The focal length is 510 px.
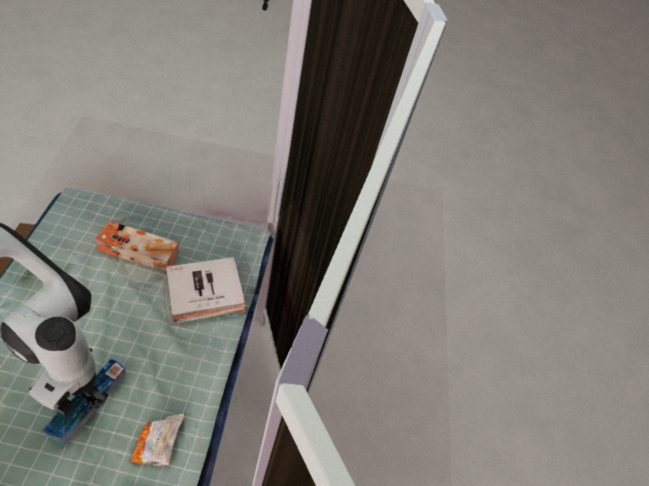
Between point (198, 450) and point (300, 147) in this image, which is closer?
point (198, 450)

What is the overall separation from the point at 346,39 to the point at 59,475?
1.127 m

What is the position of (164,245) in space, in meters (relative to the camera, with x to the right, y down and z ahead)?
(-0.474, 0.006, 1.525)

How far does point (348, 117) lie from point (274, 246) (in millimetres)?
902

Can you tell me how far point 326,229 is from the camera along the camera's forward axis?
1.212m

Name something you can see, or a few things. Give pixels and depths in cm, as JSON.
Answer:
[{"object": "orange biscuit box", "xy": [109, 237], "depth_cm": 150.8}]

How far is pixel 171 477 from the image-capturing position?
3.920ft

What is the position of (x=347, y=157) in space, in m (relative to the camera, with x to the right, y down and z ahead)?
(0.046, -0.170, 1.021)

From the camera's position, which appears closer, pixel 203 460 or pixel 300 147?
pixel 203 460

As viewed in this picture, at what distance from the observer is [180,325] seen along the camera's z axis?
56.29 inches

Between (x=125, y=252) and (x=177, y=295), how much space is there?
0.219 m

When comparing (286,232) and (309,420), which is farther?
(286,232)

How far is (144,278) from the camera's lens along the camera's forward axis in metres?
1.503

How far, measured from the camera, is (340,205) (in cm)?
109.7

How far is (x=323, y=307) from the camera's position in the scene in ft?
1.186

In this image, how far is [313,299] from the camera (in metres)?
1.405

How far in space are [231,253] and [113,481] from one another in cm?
69.6

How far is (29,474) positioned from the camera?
115.5cm
